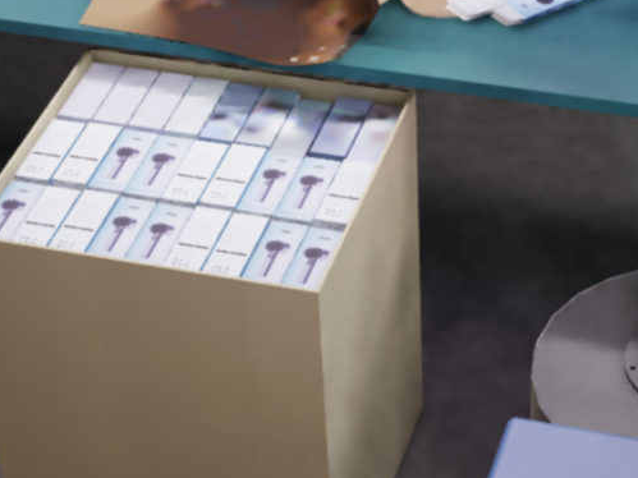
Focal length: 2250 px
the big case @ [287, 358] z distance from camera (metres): 3.34
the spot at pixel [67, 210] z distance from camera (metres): 3.46
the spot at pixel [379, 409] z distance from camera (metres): 3.72
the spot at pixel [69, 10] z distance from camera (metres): 3.76
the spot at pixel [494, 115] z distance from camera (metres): 4.77
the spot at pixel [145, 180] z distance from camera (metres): 3.51
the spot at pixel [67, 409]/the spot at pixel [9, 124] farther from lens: spot at pixel [9, 124]
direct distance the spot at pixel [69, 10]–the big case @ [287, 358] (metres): 0.79
